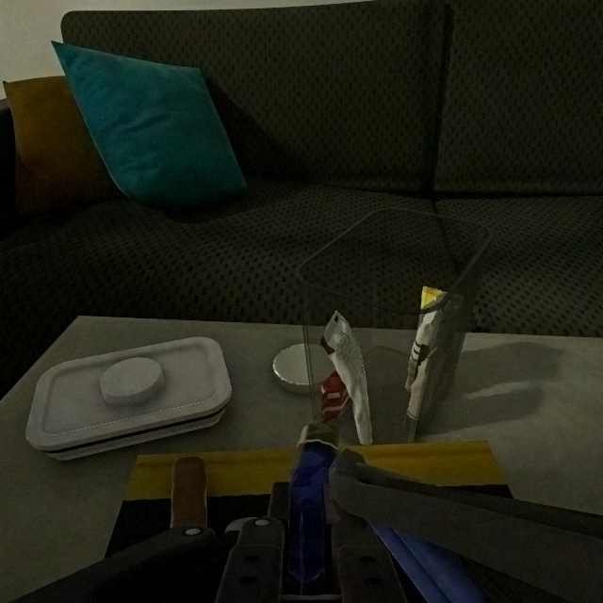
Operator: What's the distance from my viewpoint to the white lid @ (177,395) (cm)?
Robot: 40.7 cm
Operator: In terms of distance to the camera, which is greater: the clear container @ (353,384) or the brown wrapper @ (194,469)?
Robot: The clear container
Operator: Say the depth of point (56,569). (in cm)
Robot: 31.2 cm
